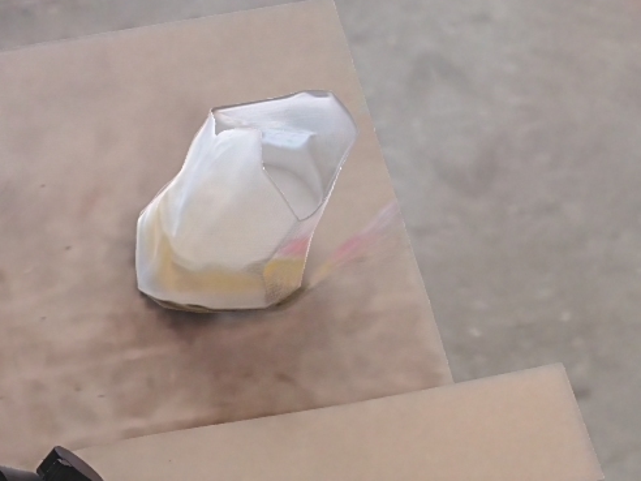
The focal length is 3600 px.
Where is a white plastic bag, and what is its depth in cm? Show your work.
Location: (245, 194)
Opposite edges: (195, 312), (278, 96)
Apparent span = sqrt((278 - 195)**2 + (312 - 96)**2) = 231 px
Real span ~ 29.1 cm
Depth = focal length * real span / apparent span = 3600 * 29.1 / 231 = 453.5 cm
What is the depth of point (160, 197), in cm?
458.4
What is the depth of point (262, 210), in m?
4.434
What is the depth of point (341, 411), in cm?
443.8
